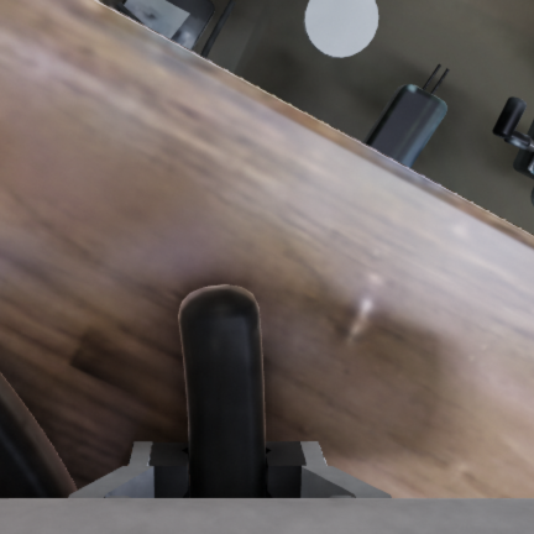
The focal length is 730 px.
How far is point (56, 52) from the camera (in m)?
0.19
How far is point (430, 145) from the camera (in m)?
1.05
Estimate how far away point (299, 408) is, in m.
0.21
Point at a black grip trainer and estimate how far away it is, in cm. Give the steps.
Pixel: (221, 350)
Opposite edges: (186, 394), (264, 389)
Apparent size = sqrt((264 - 186)^2 + (394 - 389)^2) = 78 px
Actual size: about 1.9 cm
Depth = focal length * actual size / apparent size = 730 * 1.9 / 78 = 17.8 cm
